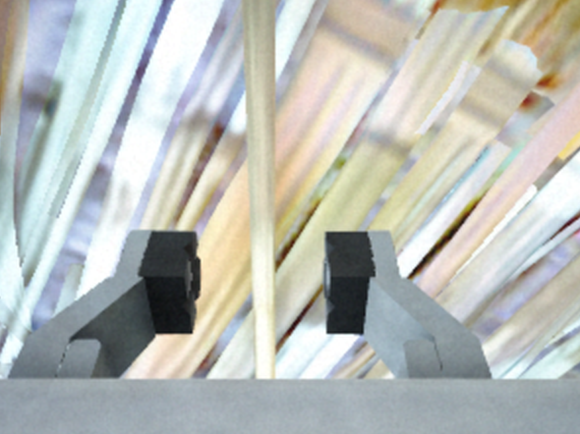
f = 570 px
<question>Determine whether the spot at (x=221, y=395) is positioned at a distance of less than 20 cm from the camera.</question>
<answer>Yes</answer>
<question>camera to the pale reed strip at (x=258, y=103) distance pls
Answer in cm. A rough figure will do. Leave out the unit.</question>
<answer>15</answer>
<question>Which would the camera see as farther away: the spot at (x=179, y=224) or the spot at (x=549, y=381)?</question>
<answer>spot at (x=179, y=224)</answer>
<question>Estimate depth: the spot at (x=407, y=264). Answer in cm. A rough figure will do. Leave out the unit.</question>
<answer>20</answer>
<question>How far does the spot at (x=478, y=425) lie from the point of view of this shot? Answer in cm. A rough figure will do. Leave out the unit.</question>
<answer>8</answer>
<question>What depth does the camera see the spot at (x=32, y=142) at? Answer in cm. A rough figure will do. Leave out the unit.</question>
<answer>17</answer>
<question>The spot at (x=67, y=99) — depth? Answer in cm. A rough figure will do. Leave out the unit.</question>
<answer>16</answer>
